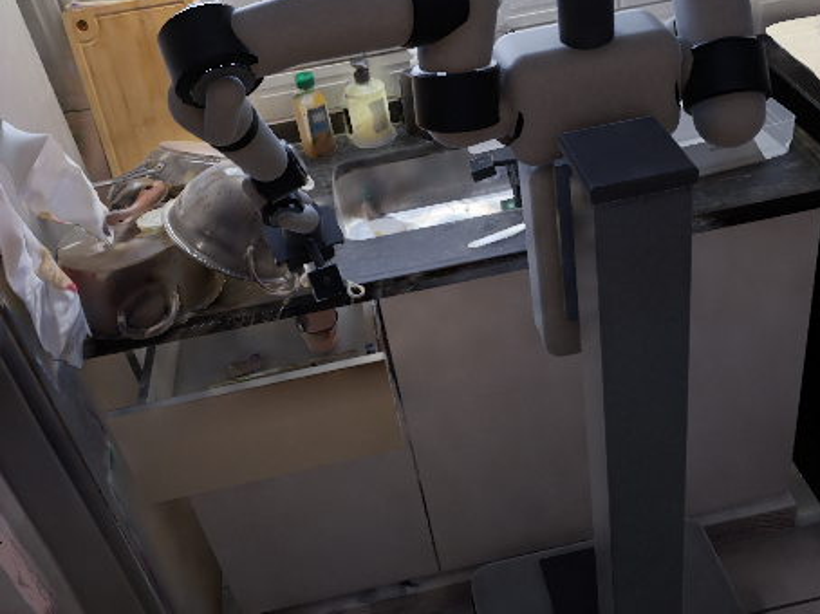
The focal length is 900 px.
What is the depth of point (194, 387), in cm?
154.0
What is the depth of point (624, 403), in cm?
103.7
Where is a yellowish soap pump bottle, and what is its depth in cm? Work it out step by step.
Pixel: (378, 120)
Edge pixels: (363, 83), (376, 147)
Size in pixels = √((376 - 363)² + (147 - 83)²) = 65 px
Physical size ≈ 12.5 cm
Depth = focal length × physical size / size in pixels = 900 × 12.5 / 65 = 173.1 cm
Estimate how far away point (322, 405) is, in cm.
135.0
